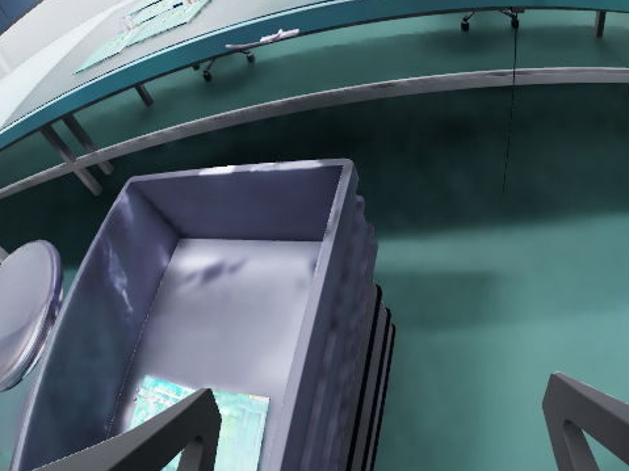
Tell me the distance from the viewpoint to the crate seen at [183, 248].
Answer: 74.4 centimetres
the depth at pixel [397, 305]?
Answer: 94.5 centimetres
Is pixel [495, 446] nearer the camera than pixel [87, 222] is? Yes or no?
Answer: yes
